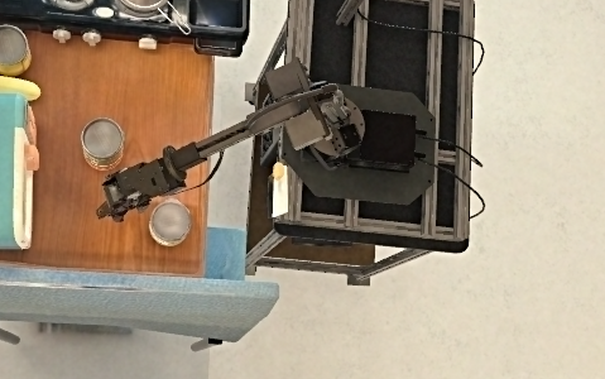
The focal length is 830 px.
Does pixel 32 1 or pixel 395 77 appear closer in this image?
pixel 32 1

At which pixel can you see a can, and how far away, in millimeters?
(169, 214), 1313 millimeters

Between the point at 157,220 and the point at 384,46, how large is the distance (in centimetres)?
54.4

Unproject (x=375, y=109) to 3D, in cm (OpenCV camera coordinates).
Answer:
(12.7, -13.9, 144.8)

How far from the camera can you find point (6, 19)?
4.385ft

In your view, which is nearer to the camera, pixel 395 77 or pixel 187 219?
pixel 187 219

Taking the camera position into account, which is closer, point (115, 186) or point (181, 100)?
point (115, 186)

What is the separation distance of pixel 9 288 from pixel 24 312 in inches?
7.47

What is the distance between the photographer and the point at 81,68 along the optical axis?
1382 mm

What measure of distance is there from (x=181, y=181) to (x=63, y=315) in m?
0.440

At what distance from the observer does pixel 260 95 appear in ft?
6.546

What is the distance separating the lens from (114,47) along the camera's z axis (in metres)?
1.403

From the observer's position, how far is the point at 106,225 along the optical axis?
1.334 m

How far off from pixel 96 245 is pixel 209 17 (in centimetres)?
43.9

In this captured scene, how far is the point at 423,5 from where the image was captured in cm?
157.1

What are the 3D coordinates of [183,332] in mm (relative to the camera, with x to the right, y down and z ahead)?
(-225, 271, 1547)

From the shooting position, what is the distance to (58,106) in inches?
53.53

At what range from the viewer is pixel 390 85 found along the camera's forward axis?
4.997 feet
